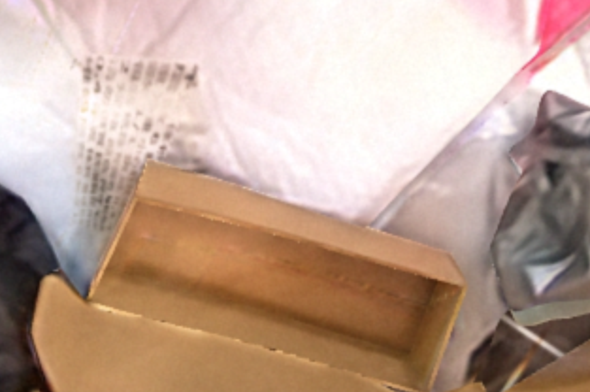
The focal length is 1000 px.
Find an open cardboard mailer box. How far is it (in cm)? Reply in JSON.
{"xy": [278, 345], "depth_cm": 52.6}
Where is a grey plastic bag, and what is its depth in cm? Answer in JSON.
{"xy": [551, 259], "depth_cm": 53.7}
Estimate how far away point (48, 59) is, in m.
0.566
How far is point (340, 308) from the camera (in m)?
0.568
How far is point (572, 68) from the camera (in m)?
0.583
